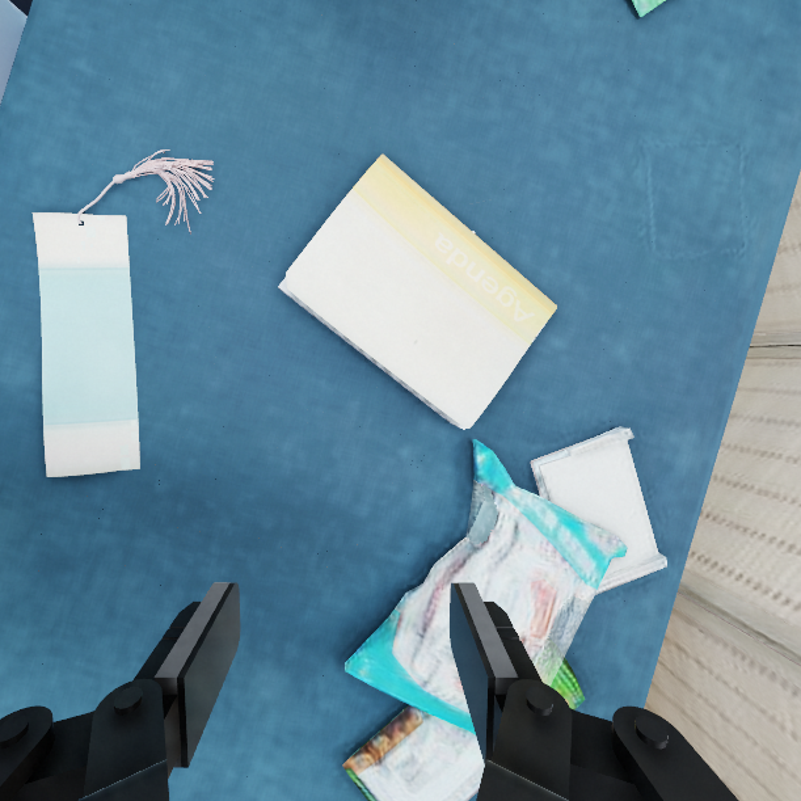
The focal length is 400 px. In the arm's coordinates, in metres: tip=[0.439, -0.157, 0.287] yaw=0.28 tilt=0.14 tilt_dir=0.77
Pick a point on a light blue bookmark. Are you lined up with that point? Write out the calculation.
Light blue bookmark: pixel (98, 403)
Spot straight below the gripper: (324, 450)
Gap right in the picture ~ -0.182 m
Gap up in the picture ~ 0.045 m
Picture right, in the arm's axes = (cos(yaw), sin(yaw)) = (cos(0.28), sin(0.28)) = (0.961, 0.276)
Picture up, in the arm's axes = (-sin(yaw), cos(yaw)) = (-0.276, 0.961)
Move = gap right * picture right + gap up * picture up = -0.182 * (0.961, 0.276) + 0.045 * (-0.276, 0.961) = (-0.187, -0.007) m
Goal = tip + move = (0.439, -0.157) + (-0.187, -0.007) = (0.252, -0.164) m
Distance to move = sqrt((-0.187)**2 + (-0.007)**2) = 0.187 m
Lined up (within 0.02 m)? 0.187 >= 0.02, so no
